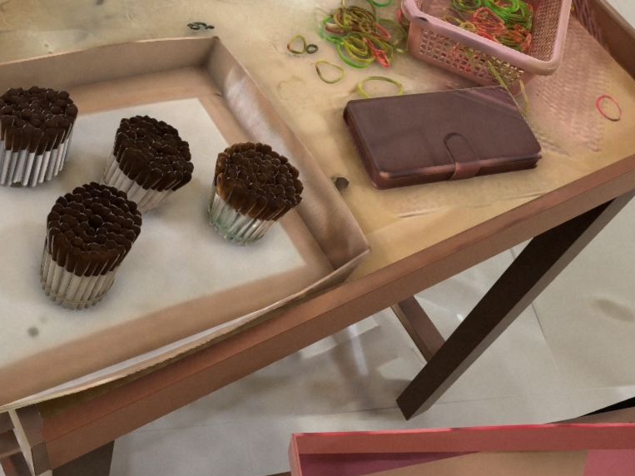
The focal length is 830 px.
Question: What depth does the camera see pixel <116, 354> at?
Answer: about 0.552m

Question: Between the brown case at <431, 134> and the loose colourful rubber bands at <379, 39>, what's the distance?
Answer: about 0.137m

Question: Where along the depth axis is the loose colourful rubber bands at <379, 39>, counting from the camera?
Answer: about 0.834m

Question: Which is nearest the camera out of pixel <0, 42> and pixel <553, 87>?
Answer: pixel <0, 42>

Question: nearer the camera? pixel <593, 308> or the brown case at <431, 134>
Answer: the brown case at <431, 134>

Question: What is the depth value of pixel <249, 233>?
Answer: about 0.636m

